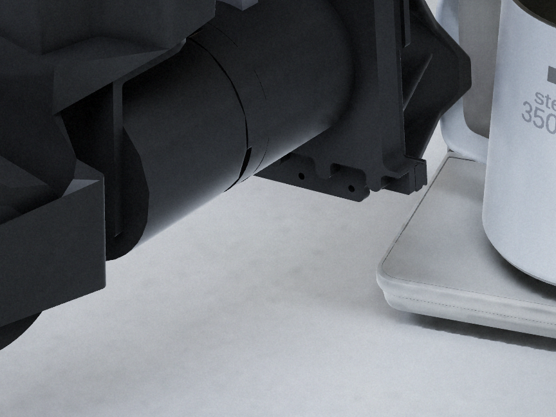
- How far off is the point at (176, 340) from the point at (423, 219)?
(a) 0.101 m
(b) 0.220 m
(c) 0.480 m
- a
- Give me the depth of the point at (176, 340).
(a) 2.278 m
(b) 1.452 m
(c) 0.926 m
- c
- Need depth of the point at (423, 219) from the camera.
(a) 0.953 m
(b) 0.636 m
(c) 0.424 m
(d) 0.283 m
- a
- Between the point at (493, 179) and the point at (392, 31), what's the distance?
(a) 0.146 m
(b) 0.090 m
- b
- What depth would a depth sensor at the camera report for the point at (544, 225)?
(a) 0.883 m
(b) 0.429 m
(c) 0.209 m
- a
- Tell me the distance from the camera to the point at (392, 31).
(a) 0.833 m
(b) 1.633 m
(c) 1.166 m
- a
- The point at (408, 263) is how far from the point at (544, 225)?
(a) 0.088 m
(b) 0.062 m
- b
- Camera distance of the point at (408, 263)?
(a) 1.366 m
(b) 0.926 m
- b
